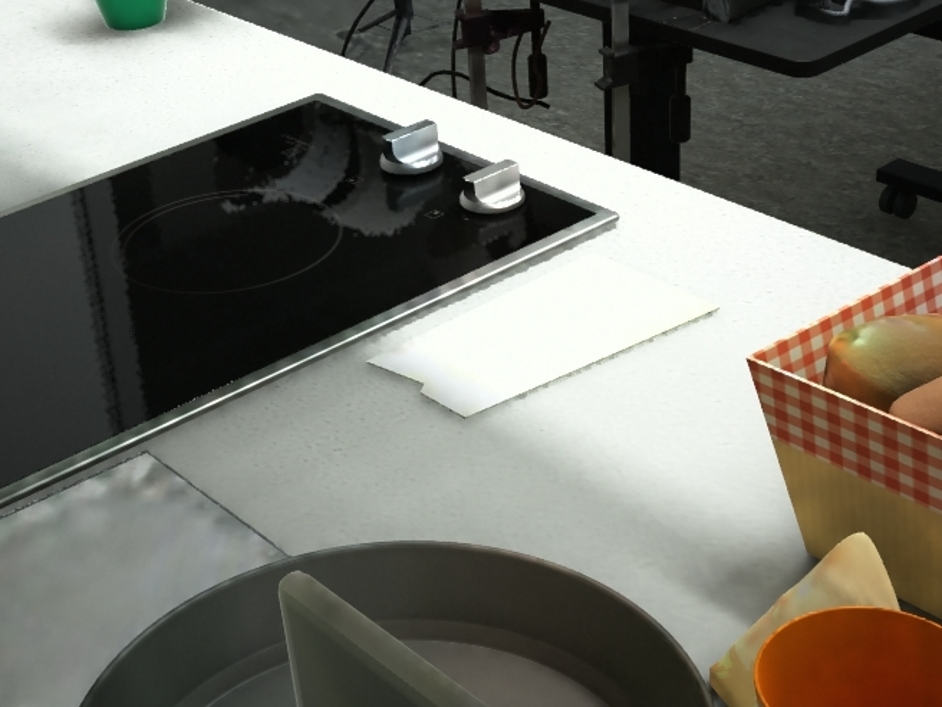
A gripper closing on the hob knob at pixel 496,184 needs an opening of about 3.8 centimetres.
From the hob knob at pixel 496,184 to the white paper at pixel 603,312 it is 14.7 centimetres.
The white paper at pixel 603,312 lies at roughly 97.8 centimetres from the camera.
